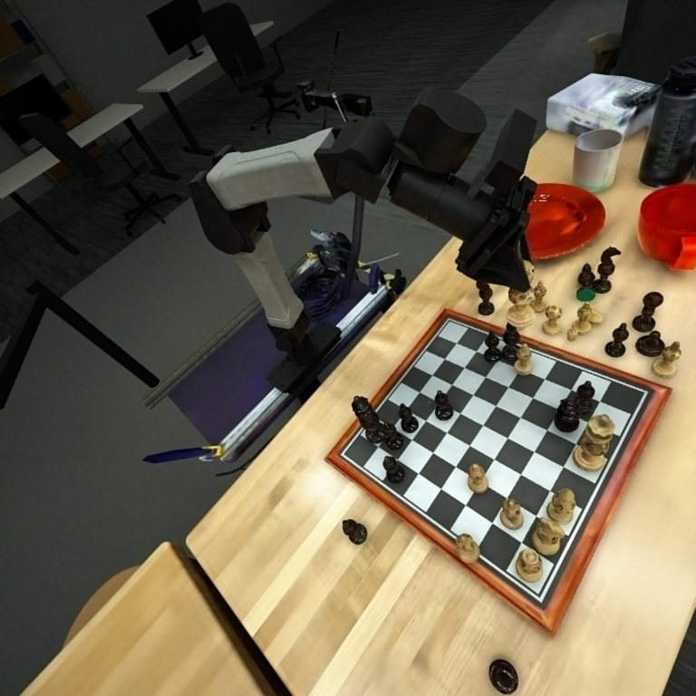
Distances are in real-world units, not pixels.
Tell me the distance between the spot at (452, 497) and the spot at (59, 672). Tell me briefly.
Approximately 25.5 inches.

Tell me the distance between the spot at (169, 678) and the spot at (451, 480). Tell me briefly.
Approximately 18.9 inches.

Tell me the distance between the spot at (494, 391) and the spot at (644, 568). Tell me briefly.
Approximately 11.0 inches.

